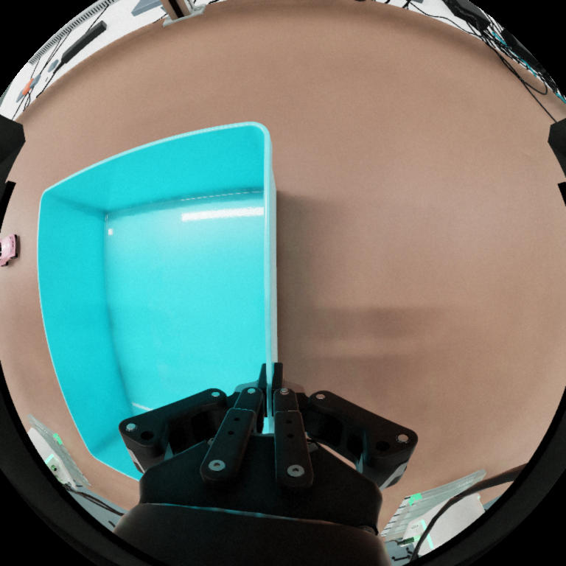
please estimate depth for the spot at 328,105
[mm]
approx. 209 mm
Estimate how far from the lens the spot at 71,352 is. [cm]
approx. 18.1 cm
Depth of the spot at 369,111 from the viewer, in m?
approx. 0.207 m
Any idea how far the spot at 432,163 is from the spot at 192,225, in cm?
approx. 28.1 cm
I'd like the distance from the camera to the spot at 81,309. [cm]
approx. 20.2 cm
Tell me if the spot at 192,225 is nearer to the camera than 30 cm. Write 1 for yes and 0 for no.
1
